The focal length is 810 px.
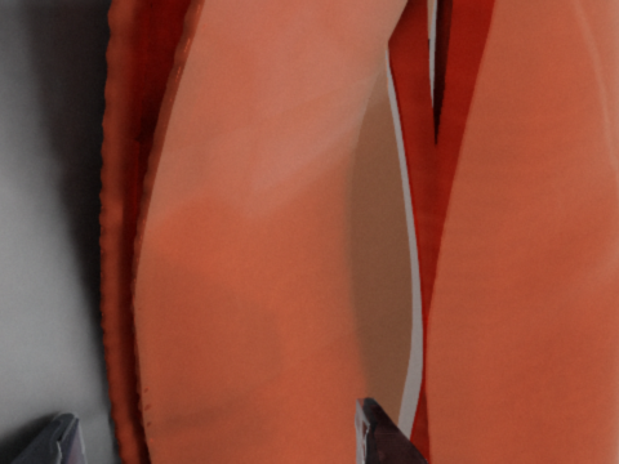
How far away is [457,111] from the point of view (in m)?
0.100

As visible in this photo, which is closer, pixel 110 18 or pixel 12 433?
pixel 110 18

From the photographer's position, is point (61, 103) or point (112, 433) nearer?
point (61, 103)

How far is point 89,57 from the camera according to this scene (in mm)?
92

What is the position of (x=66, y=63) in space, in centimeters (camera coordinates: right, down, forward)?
(-2.8, -1.9, 9.0)

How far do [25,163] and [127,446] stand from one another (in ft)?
0.143

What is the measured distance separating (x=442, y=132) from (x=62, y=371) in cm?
5.8

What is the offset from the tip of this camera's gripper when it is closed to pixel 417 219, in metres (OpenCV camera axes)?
(0.026, -0.029, 0.003)

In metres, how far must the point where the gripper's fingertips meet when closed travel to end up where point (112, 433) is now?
0.017

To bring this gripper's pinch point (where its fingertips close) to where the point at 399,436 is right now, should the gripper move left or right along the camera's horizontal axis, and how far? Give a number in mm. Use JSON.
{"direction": "right", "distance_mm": 23}

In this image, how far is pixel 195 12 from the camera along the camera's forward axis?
0.232ft

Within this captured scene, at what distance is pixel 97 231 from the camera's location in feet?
0.329

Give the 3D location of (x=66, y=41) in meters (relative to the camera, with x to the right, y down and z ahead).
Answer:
(-0.027, -0.021, 0.089)

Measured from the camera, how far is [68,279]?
3.94 inches

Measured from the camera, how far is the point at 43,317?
9.9 cm

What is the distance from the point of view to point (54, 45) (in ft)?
0.291

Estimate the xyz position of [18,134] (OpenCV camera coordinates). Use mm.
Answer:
(-33, -11, 89)

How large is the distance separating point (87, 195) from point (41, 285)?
0.041 ft

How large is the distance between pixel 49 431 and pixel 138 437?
15 mm

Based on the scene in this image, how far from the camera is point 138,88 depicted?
83mm

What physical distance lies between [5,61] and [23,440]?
0.161 ft

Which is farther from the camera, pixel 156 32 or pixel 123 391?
pixel 123 391

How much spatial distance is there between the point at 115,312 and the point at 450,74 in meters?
0.051

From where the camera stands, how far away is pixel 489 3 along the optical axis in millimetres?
91
